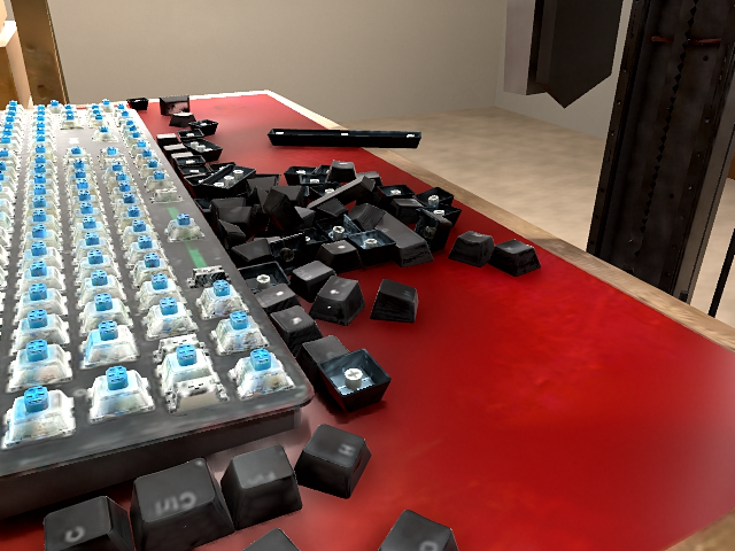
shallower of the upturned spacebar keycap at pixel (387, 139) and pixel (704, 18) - the upturned spacebar keycap at pixel (387, 139)
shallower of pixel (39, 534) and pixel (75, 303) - pixel (39, 534)
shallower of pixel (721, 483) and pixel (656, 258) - pixel (721, 483)
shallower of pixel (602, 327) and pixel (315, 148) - pixel (602, 327)
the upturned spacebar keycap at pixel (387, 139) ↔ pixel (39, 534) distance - 36.5 centimeters
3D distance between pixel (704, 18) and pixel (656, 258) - 30.5 centimeters
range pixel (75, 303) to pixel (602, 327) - 19.6 centimeters
